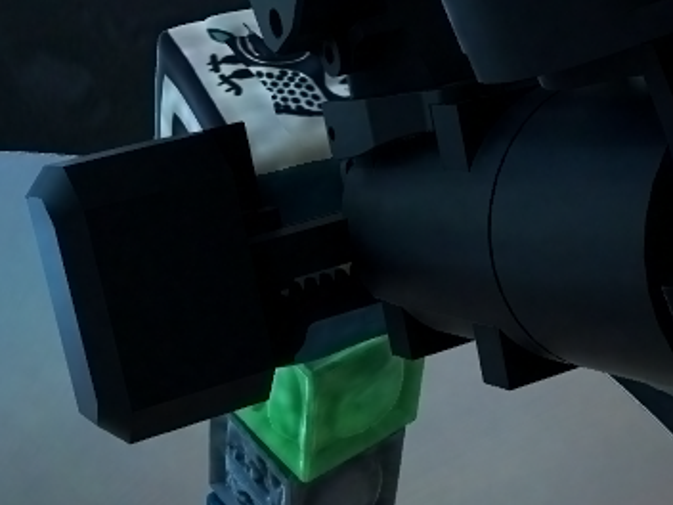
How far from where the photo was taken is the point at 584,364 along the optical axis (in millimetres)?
253

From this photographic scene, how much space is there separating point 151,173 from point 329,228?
44 mm

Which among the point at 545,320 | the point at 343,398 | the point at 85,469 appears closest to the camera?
the point at 545,320

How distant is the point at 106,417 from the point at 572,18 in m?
0.139

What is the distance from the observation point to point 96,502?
0.681 meters

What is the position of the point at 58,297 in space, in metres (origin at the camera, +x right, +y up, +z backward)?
(-0.060, -0.010, -0.294)

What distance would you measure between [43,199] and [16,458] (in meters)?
0.447

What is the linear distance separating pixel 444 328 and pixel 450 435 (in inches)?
17.39

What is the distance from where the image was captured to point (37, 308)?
2.592 feet

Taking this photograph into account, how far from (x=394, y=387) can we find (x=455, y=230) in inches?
9.24

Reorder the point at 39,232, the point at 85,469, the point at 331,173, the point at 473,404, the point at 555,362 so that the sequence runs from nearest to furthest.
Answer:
the point at 555,362, the point at 39,232, the point at 331,173, the point at 85,469, the point at 473,404

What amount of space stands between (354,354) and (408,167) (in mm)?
184

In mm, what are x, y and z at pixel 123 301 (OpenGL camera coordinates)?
(-44, -10, -280)

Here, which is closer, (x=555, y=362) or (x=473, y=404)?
(x=555, y=362)

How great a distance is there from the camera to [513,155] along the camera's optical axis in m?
0.248

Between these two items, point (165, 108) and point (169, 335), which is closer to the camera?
point (169, 335)

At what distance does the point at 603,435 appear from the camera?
735 mm

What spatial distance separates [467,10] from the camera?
214 mm

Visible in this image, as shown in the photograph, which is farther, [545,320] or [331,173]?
[331,173]

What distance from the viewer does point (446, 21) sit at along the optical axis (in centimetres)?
27.7

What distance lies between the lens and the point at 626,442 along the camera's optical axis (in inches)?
28.81

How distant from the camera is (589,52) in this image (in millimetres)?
203

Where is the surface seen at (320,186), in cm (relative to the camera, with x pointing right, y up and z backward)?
(-0.4, 1.7, -35.8)
